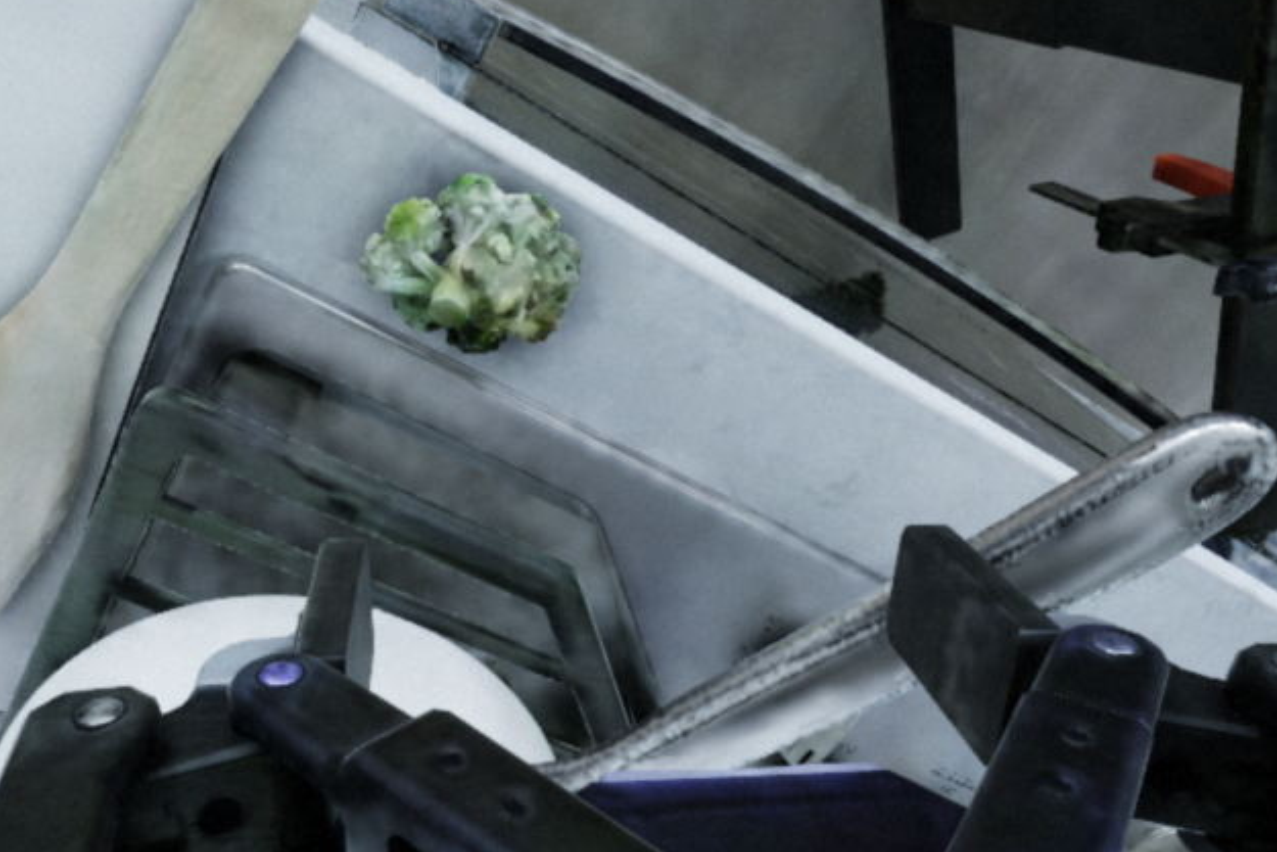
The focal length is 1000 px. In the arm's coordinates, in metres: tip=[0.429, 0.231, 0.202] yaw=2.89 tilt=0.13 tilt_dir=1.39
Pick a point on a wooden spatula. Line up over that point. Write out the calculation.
Wooden spatula: pixel (21, 456)
Going straight down, the gripper lands at: (542, 267)
Error right in the picture ≈ -0.172 m
Error up in the picture ≈ -0.063 m
Picture right, in the arm's axes = (cos(yaw), sin(yaw)) = (cos(2.89), sin(2.89)) = (-0.969, 0.249)
Picture up, in the arm's axes = (-sin(yaw), cos(yaw)) = (-0.249, -0.969)
Move = error right * picture right + error up * picture up = -0.172 * (-0.969, 0.249) + (-0.063) * (-0.249, -0.969) = (0.182, 0.018) m
New position = tip + move = (0.429, 0.231) + (0.182, 0.018) = (0.611, 0.249) m
Length of the move = sqrt(0.182^2 + 0.018^2) = 0.183 m
Lined up to begin with (within 0.02 m)? 0.183 >= 0.02, so no
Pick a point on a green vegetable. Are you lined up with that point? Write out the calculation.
Green vegetable: pixel (493, 301)
Going straight down, the gripper lands at: (542, 267)
Error right in the picture ≈ -0.015 m
Error up in the picture ≈ -0.007 m
Picture right, in the arm's axes = (cos(yaw), sin(yaw)) = (cos(2.89), sin(2.89)) = (-0.969, 0.249)
Picture up, in the arm's axes = (-sin(yaw), cos(yaw)) = (-0.249, -0.969)
Move = error right * picture right + error up * picture up = -0.015 * (-0.969, 0.249) + (-0.007) * (-0.249, -0.969) = (0.016, 0.003) m
New position = tip + move = (0.429, 0.231) + (0.016, 0.003) = (0.445, 0.234) m
Length of the move = sqrt(0.016^2 + 0.003^2) = 0.016 m
Lined up (within 0.02 m)? 0.016 < 0.02, so yes
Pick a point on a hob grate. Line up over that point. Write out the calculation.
Hob grate: pixel (233, 419)
Going straight down, the gripper lands at: (542, 267)
Error right in the picture ≈ -0.095 m
Error up in the picture ≈ -0.040 m
Picture right, in the arm's axes = (cos(yaw), sin(yaw)) = (cos(2.89), sin(2.89)) = (-0.969, 0.249)
Picture up, in the arm's axes = (-sin(yaw), cos(yaw)) = (-0.249, -0.969)
Move = error right * picture right + error up * picture up = -0.095 * (-0.969, 0.249) + (-0.040) * (-0.249, -0.969) = (0.102, 0.015) m
New position = tip + move = (0.429, 0.231) + (0.102, 0.015) = (0.531, 0.246) m
Length of the move = sqrt(0.102^2 + 0.015^2) = 0.103 m
Lined up to begin with (within 0.02 m)? 0.103 >= 0.02, so no
